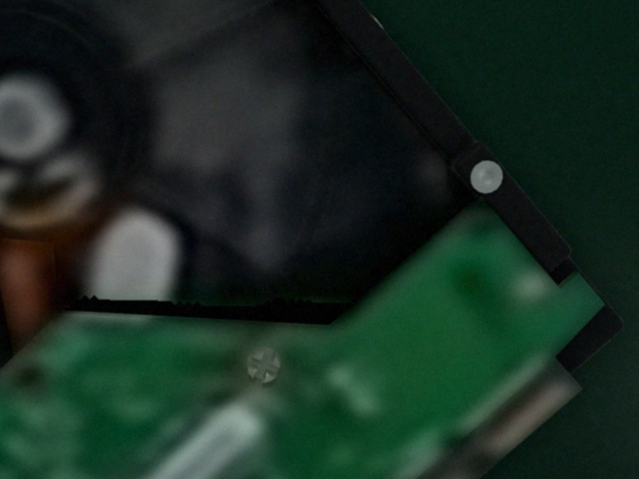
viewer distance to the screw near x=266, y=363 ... 12 cm
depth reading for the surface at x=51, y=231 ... 12 cm
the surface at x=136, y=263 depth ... 12 cm
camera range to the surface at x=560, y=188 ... 15 cm
